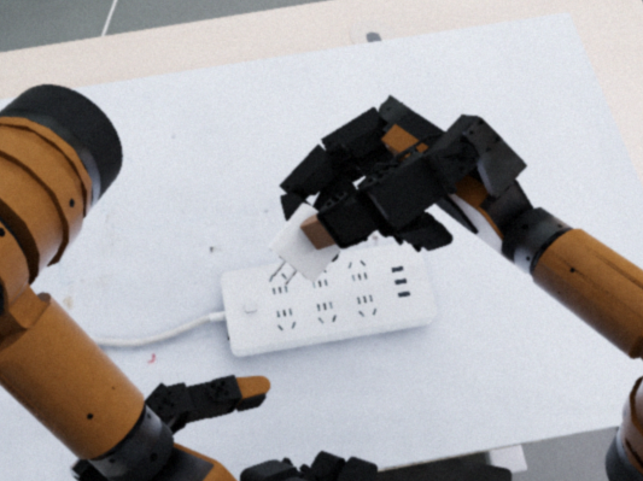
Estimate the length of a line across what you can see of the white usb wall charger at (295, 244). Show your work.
True span ~ 4.8 cm
Edge pixels: (279, 231), (325, 267)
Span in pixels = sqrt((325 - 279)**2 + (267 - 231)**2) = 58 px
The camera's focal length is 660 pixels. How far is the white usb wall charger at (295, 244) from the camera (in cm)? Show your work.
Depth = focal length * true span / span in pixels = 660 * 4.8 / 58 = 54.6 cm
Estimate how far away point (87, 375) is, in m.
0.354
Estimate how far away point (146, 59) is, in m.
0.856
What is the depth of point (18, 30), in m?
1.704
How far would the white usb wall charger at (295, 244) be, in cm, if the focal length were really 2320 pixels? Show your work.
Depth = focal length * true span / span in pixels = 2320 * 4.8 / 58 = 192.0 cm
